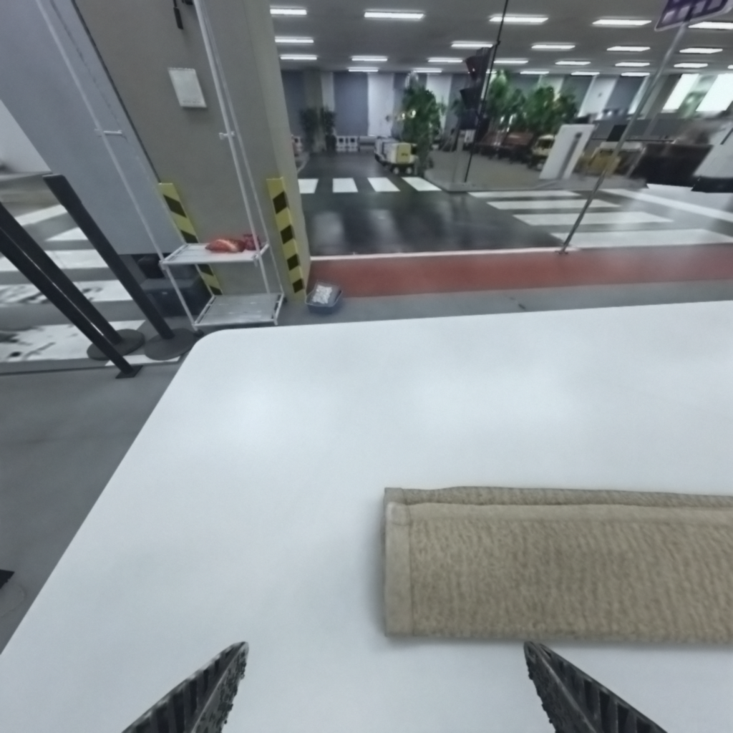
[request] Can you tell me which is farther away, the rack at 248,311 or the long brown towel at 610,559?
[reply] rack
[request] How far away from the viewer does the spot at 36,487 sit? Answer in cm. Just the number.
[reply] 98.1
[request] Is the spot at 620,441 less than 11 centimeters out from the lens? (Y/N)
[reply] N
[request] Guess how far the spot at 414,432 is from the lens. Answer in cm. Just the number.
[reply] 26.1
